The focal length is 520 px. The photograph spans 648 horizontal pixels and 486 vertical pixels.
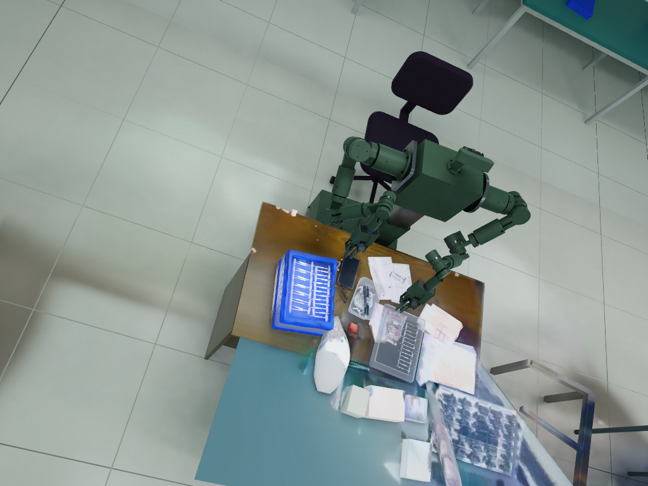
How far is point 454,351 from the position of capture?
8.336ft

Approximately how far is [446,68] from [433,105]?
0.276 metres

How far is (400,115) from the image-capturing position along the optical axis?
349.1 cm

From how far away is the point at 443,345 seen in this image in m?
2.530

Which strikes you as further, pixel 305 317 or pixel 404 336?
pixel 404 336

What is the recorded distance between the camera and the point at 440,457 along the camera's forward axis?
2298 mm

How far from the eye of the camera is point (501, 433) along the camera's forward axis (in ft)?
8.106

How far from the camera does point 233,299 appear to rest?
252.0cm

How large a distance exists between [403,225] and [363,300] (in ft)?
1.438

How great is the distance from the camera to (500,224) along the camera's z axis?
7.808ft

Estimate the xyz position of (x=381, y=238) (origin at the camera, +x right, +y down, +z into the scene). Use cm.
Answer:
(29.9, -2.5, 273.4)

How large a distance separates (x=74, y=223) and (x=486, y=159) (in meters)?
2.189

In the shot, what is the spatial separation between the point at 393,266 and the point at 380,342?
1.291 feet

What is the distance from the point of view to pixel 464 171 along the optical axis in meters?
2.226

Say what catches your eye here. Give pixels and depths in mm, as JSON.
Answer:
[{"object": "large white paper", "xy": [459, 364], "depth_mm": 2524}]

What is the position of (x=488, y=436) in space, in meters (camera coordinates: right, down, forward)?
(0.765, 0.903, 2.438)

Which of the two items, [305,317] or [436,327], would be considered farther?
[436,327]

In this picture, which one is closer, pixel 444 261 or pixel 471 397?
pixel 444 261
